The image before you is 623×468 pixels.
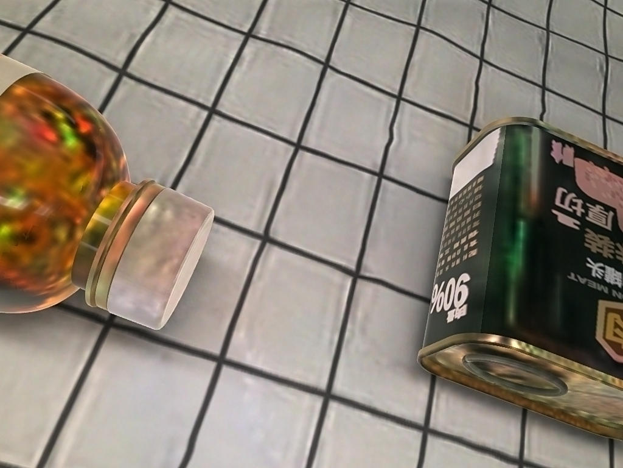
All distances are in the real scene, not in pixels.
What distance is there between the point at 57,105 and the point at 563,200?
0.157m

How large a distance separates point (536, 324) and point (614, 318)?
2.9 centimetres

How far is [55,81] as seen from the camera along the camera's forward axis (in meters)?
0.134

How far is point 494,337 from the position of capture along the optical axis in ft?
0.478

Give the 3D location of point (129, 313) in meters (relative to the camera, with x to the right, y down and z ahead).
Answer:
(-0.048, 0.021, 0.134)

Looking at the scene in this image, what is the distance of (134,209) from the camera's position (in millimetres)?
130

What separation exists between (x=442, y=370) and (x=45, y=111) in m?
0.151

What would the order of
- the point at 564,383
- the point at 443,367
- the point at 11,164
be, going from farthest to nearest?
1. the point at 443,367
2. the point at 564,383
3. the point at 11,164

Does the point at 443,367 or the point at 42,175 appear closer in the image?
the point at 42,175

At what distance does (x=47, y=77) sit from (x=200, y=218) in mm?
54

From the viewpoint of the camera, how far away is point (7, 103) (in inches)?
4.76

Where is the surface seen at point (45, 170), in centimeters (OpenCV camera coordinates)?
(-6.3, -1.5, 12.0)

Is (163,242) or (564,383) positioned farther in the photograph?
(564,383)

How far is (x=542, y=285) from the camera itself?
0.512ft

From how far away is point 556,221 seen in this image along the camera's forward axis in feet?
0.552

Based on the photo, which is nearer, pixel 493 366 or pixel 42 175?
pixel 42 175

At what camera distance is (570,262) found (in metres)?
0.163

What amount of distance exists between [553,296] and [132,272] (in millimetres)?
122

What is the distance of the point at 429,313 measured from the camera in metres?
0.181

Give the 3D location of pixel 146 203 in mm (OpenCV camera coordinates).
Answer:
(-43, -8, 132)

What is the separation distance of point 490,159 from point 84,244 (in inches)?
5.37

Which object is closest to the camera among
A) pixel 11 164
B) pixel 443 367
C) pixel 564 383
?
pixel 11 164

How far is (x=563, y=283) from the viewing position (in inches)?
6.24
